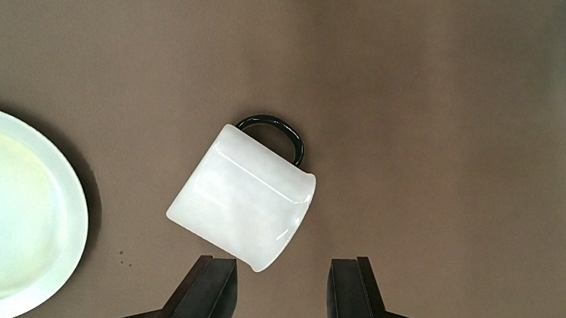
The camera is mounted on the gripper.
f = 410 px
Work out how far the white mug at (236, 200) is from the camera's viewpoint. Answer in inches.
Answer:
11.5 inches
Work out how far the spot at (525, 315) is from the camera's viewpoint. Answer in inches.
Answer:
17.4 inches
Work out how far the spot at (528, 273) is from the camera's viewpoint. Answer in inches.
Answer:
16.9 inches
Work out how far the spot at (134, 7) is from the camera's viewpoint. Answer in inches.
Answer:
13.4 inches
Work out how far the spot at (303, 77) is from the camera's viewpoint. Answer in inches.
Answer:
14.3 inches
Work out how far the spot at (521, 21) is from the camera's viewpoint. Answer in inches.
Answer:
14.5 inches
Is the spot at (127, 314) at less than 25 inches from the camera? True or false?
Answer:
true
